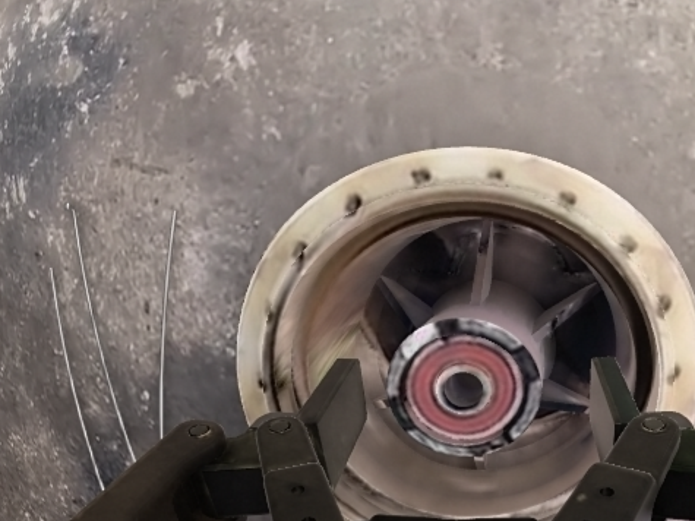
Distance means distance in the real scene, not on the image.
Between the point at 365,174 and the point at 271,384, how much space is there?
0.08 m

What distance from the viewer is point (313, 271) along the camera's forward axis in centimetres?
18.3

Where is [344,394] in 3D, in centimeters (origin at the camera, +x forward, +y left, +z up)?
(14.5, 0.2, -3.6)

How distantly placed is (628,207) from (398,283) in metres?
0.11

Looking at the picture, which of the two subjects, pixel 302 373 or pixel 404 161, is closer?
pixel 404 161

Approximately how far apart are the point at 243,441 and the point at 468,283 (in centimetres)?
13.4

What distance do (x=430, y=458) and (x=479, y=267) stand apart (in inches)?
3.75

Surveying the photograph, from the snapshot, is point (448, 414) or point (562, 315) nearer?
point (448, 414)

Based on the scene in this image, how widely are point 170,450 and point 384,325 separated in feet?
0.47

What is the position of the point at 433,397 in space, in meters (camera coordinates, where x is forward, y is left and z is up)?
(0.167, -0.026, -0.043)

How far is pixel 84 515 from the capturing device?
90mm

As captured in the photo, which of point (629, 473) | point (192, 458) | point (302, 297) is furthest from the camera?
point (302, 297)

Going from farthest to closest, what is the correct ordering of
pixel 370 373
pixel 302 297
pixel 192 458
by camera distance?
pixel 370 373, pixel 302 297, pixel 192 458

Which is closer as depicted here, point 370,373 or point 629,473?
point 629,473

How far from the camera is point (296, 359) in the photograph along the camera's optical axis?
0.19 metres

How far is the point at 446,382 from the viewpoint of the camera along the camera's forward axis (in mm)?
168

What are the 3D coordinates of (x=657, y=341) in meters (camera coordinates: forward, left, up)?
(0.149, -0.096, -0.028)

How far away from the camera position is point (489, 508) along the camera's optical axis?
187mm

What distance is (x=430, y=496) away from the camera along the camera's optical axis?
0.653ft

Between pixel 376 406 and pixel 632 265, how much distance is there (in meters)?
0.13

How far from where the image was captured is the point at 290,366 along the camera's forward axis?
0.632 feet

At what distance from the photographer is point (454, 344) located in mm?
164

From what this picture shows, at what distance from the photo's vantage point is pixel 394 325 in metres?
0.24
